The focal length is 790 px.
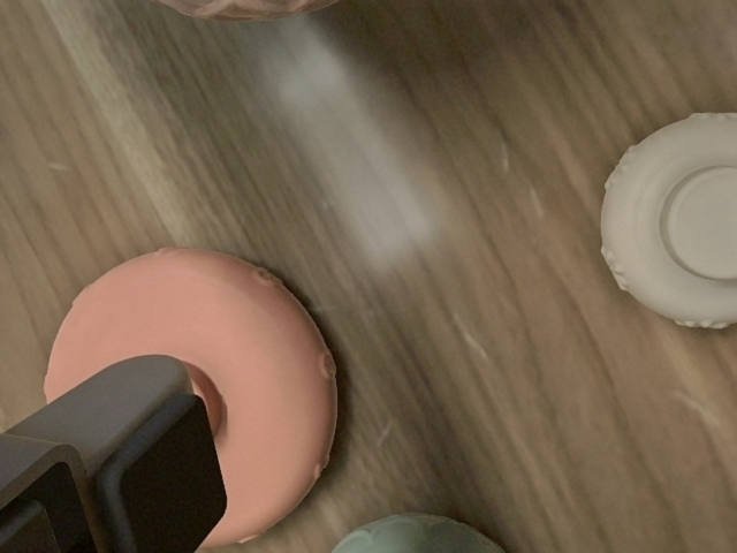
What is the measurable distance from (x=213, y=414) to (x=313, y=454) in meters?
0.029

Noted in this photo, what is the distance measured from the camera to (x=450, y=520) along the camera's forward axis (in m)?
0.220

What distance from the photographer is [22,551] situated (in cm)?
8.8

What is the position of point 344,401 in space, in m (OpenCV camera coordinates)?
(-0.007, 0.036, 0.228)

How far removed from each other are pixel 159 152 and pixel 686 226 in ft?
0.474

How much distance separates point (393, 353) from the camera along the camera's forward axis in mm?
224

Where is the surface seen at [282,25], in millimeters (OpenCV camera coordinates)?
(-24, -69, 220)

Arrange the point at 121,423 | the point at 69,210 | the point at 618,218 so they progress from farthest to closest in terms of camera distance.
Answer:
the point at 69,210, the point at 618,218, the point at 121,423

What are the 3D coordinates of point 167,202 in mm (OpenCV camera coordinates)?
(-59, -22, 232)

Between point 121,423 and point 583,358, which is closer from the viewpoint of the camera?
point 121,423

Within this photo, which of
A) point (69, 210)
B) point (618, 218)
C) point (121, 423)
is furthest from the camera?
point (69, 210)

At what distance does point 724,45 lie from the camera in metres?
0.200

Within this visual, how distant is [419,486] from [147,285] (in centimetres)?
9.5

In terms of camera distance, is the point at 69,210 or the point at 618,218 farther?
the point at 69,210

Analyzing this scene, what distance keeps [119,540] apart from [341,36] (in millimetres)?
155

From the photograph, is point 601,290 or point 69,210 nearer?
point 601,290

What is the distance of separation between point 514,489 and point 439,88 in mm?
112

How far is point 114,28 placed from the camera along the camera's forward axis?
230mm

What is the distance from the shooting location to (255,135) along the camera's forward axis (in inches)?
8.86

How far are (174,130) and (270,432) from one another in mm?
90

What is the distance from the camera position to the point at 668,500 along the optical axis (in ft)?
0.702

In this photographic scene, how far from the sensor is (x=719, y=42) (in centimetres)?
20.0

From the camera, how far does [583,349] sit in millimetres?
214
